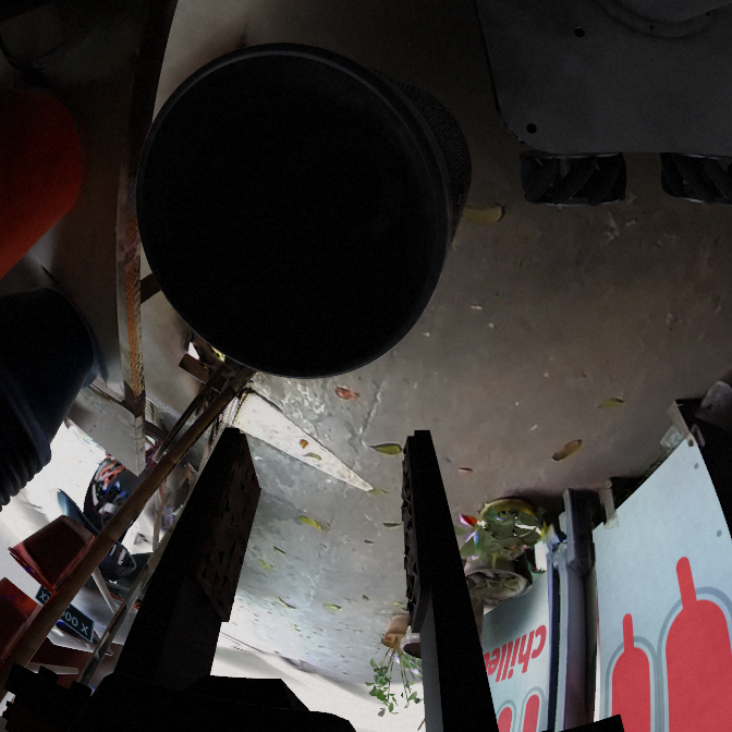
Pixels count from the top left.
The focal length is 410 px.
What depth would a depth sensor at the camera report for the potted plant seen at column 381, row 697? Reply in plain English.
Around 1.436 m.

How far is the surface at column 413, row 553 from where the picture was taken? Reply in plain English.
0.077 m, roughly.

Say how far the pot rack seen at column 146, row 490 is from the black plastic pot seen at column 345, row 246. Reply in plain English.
They're about 0.627 m apart.

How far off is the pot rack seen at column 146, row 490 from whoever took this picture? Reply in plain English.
Looks like 0.726 m.

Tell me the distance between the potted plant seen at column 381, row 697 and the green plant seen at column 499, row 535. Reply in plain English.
Approximately 1.094 m.

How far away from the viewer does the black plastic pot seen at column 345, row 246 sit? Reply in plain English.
Approximately 0.501 m.

